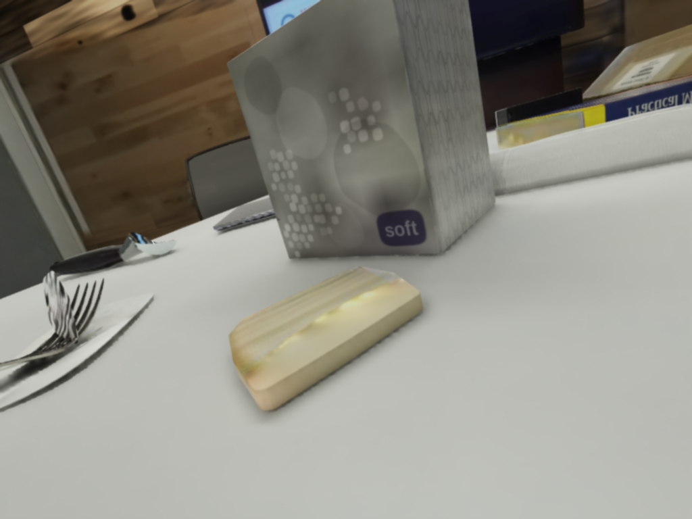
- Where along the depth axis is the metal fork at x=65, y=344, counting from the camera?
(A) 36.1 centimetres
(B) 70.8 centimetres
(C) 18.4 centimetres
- (C)
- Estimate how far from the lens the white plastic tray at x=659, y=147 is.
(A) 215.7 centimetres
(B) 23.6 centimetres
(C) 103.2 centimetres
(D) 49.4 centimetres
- (B)
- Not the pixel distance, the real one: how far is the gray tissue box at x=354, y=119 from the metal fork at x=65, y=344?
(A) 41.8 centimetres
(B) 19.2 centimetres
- (B)
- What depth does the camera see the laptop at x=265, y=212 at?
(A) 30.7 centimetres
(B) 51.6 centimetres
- (B)
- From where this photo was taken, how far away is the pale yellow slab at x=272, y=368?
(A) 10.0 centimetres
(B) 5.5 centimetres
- (A)
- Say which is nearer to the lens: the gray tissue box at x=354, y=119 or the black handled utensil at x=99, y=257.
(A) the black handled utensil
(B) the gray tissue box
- (B)
